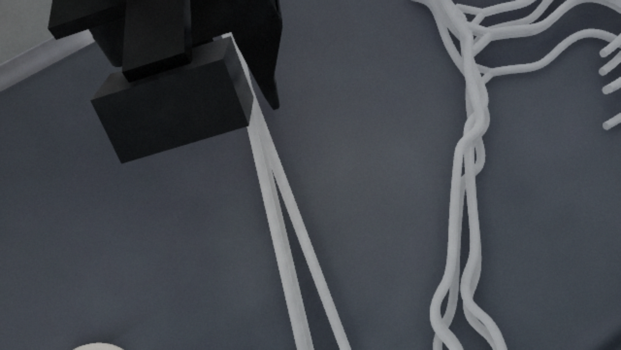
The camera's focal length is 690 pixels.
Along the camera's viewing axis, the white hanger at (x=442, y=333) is 323 mm out.
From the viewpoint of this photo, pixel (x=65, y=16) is 259 mm away.
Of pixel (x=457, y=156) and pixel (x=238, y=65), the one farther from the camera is pixel (x=457, y=156).
